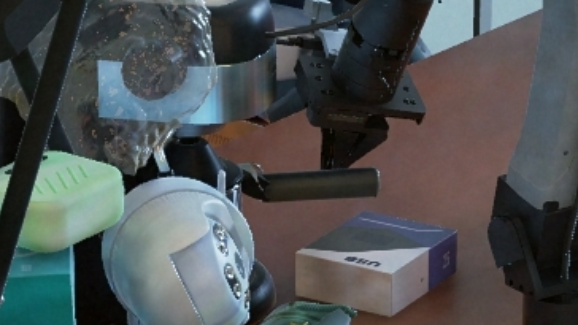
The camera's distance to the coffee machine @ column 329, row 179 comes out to 2.3 meters.
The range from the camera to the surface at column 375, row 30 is 2.3 meters.
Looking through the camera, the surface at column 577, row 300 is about 2.1 meters away.
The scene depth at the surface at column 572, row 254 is 2.1 meters.
